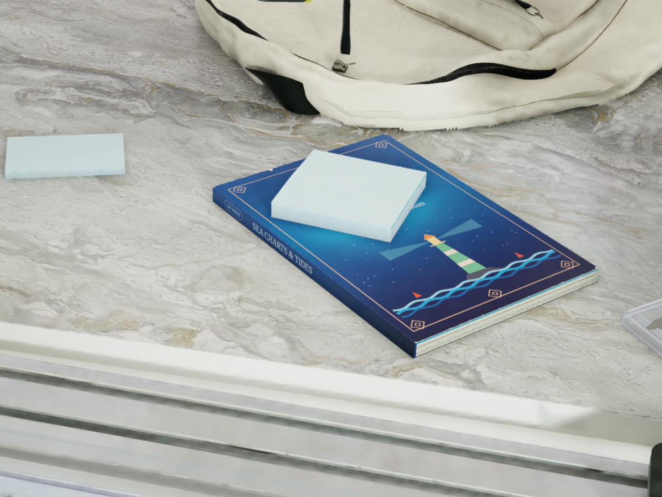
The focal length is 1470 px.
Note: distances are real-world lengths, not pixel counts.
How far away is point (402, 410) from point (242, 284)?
129 mm

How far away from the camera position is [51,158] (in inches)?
38.00

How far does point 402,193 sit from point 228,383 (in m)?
0.181

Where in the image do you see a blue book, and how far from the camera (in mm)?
(446, 257), 869 mm

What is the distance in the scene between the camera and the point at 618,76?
1093 millimetres

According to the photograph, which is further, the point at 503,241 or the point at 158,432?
the point at 503,241

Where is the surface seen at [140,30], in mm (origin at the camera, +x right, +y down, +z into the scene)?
(-151, -173, 1163)

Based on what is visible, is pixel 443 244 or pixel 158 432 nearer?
pixel 158 432

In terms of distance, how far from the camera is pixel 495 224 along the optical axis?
903 millimetres

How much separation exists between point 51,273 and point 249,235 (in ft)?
0.406

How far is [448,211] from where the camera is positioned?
91.5cm

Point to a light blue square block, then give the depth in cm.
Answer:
[326, 188], 91.1 cm

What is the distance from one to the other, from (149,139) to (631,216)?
327mm

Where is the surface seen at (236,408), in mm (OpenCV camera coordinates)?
(-49, 82, 760)

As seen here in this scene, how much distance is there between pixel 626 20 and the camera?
112.9cm

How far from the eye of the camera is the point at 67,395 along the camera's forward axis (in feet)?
2.499

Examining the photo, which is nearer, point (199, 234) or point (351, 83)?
point (199, 234)

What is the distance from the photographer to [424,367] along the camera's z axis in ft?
2.599

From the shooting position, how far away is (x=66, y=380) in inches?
30.56
